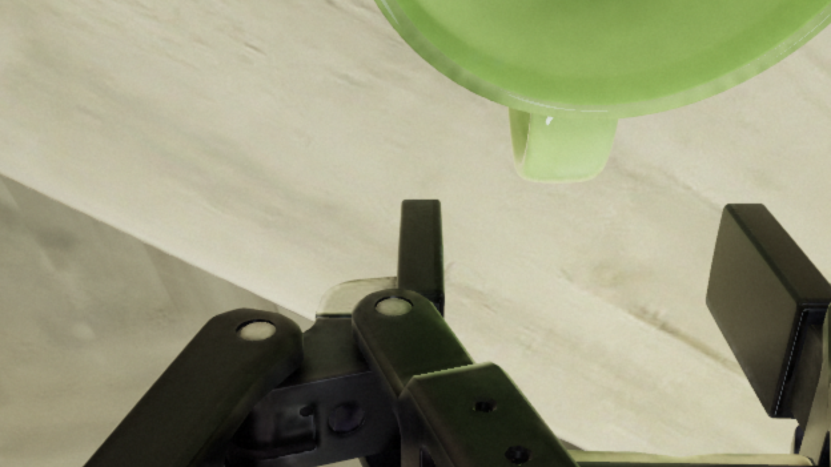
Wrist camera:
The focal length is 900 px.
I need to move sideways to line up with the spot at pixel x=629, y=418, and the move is fifty-eight millimetres right.
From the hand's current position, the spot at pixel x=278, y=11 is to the left.
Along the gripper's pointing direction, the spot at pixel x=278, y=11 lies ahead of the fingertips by ninety-four millimetres.
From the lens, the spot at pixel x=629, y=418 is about three hundred sixty-two millimetres away.
